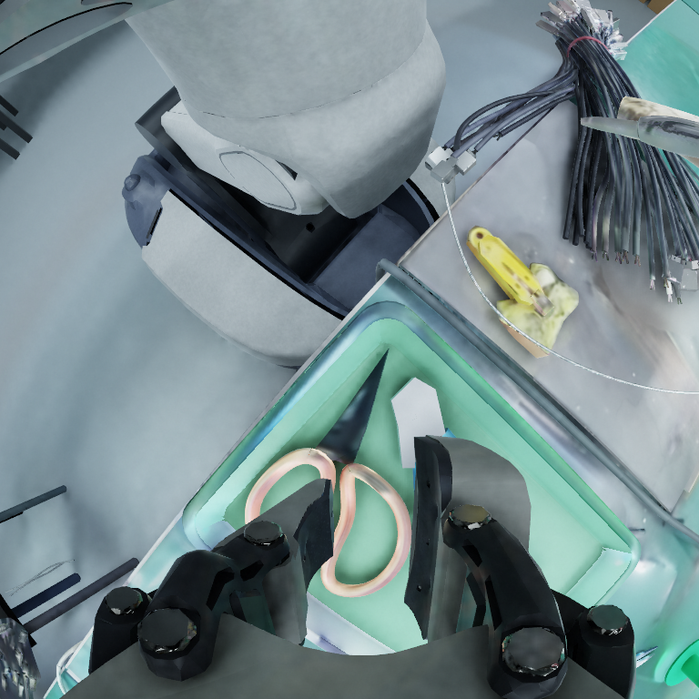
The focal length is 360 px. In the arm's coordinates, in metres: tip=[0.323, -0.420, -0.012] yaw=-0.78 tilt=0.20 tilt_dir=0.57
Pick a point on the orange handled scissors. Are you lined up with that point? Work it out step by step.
Orange handled scissors: at (347, 439)
Where the gripper would land: (370, 459)
Offset right in the picture ≈ -0.011 m
Offset up in the picture ≈ 0.011 m
Picture right, in the arm's axes = (cos(yaw), sin(yaw)) = (cos(-0.78), sin(-0.78)) = (0.711, -0.703)
Picture up, in the arm's axes = (-sin(yaw), cos(yaw)) = (0.703, 0.711)
Move = offset right × picture right + offset up × picture up = -0.011 × (0.711, -0.703) + 0.011 × (0.703, 0.711) = (0.000, 0.016) m
Target = tip + move = (0.323, -0.420) + (0.000, 0.016) = (0.323, -0.404) m
Length of the move = √(0.000² + 0.016²) = 0.016 m
Lined up (within 0.02 m)? 0.016 < 0.02, so yes
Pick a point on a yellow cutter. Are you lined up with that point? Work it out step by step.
Yellow cutter: at (513, 278)
Where the gripper would land: (370, 459)
Offset right in the picture ≈ 0.072 m
Offset up in the picture ≈ 0.091 m
Picture right, in the arm's axes = (cos(yaw), sin(yaw)) = (cos(-0.78), sin(-0.78)) = (0.711, -0.703)
Picture up, in the arm's axes = (-sin(yaw), cos(yaw)) = (0.703, 0.711)
Move = offset right × picture right + offset up × picture up = 0.072 × (0.711, -0.703) + 0.091 × (0.703, 0.711) = (0.115, 0.014) m
Target = tip + move = (0.323, -0.420) + (0.115, 0.014) = (0.438, -0.406) m
Length of the move = √(0.115² + 0.014²) = 0.116 m
Lined up (within 0.02 m)? 0.116 ≥ 0.02, so no
